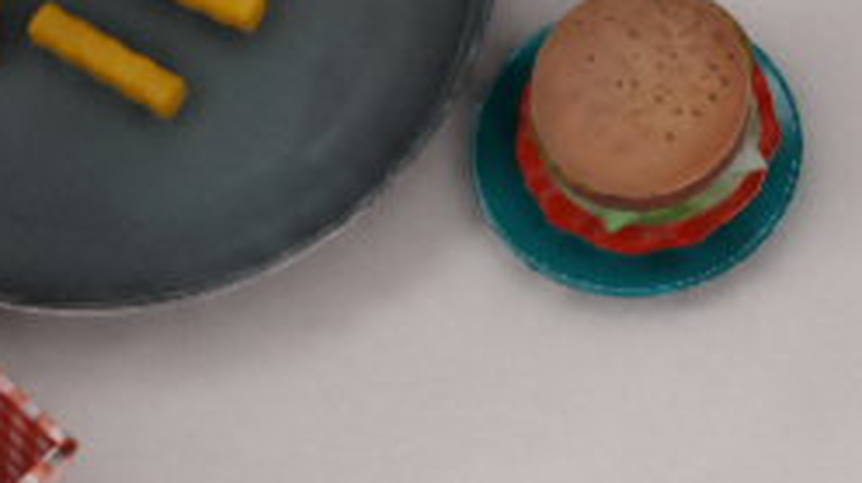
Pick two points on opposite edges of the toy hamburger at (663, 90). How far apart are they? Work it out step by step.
Actual span ≈ 6.6 cm
Edges: (531, 90), (750, 90)
Apparent span = 750 − 531 = 219 px
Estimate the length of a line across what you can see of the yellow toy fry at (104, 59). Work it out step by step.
Actual span ≈ 5.4 cm
Edges: (33, 17), (180, 103)
Apparent span = √((180 − 33)² + (103 − 17)²) = 170 px
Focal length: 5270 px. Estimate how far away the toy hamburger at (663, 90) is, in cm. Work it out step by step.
Depth = focal length × actual span / apparent span = 5270 × 6.6 / 219 = 158.8 cm
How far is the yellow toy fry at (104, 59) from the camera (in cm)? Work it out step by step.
Depth = focal length × actual span / apparent span = 5270 × 5.4 / 170 = 167.4 cm
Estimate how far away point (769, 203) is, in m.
1.616
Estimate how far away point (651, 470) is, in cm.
159.1
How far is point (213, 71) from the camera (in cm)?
163.6
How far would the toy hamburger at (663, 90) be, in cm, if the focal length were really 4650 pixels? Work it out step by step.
Depth = focal length × actual span / apparent span = 4650 × 6.6 / 219 = 140.1 cm
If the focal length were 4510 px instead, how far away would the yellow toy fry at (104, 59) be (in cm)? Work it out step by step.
Depth = focal length × actual span / apparent span = 4510 × 5.4 / 170 = 143.3 cm
